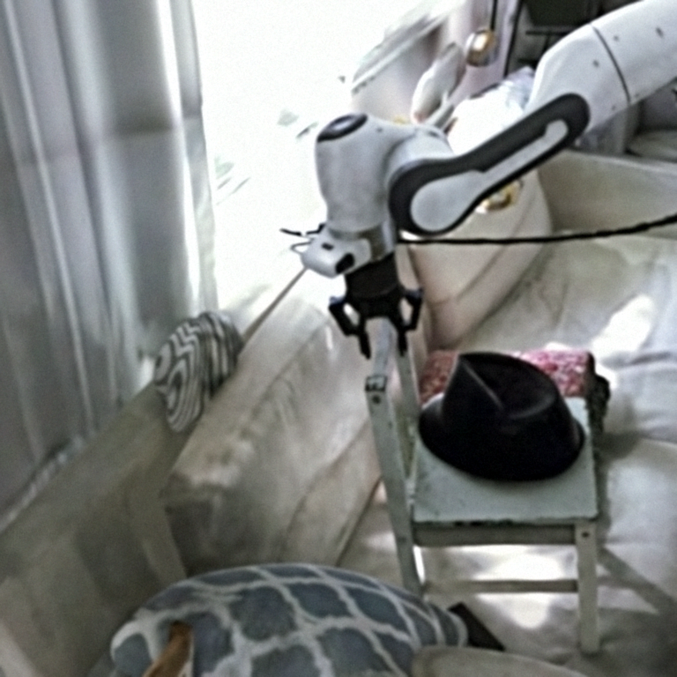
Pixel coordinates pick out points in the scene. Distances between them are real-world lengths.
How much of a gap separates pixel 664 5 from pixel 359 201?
1.394ft

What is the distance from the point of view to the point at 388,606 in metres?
1.347

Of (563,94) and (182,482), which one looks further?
(182,482)

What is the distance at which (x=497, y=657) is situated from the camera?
1.292 meters

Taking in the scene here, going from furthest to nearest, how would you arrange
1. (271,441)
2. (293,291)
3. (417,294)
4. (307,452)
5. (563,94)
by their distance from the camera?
1. (293,291)
2. (307,452)
3. (271,441)
4. (417,294)
5. (563,94)

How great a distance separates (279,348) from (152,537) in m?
0.374

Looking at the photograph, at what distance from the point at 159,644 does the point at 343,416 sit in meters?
0.658

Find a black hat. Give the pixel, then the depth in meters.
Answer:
[524, 426], 1.450 meters

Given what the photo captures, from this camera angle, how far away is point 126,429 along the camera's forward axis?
1600mm

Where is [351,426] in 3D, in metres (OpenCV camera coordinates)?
(0.023, 0.160, 1.822)

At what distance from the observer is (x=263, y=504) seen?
1.547 metres

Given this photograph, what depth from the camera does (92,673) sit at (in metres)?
1.425

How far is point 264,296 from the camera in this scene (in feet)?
6.458

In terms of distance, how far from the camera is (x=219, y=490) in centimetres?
142.6

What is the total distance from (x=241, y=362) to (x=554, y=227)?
5.127 ft

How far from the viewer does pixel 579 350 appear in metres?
2.029

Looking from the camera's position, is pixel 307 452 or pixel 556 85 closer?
pixel 556 85

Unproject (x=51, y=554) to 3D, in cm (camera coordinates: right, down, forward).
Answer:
(-39.8, 29.9, 138.8)

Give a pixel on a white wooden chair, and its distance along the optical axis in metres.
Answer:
(413, 498), 1.483 metres
